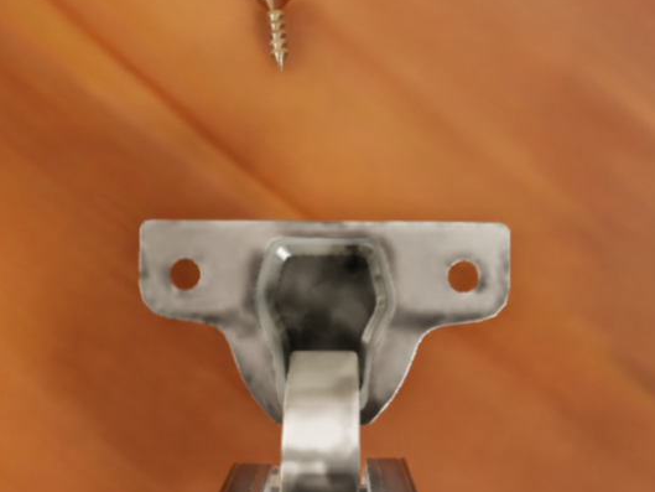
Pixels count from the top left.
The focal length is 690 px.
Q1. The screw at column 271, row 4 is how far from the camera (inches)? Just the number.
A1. 5.9

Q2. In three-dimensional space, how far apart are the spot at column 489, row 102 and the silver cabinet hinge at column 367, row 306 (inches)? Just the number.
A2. 2.3

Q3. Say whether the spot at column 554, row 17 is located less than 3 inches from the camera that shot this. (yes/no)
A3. No.

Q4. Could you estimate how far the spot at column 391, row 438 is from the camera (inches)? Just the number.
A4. 6.0

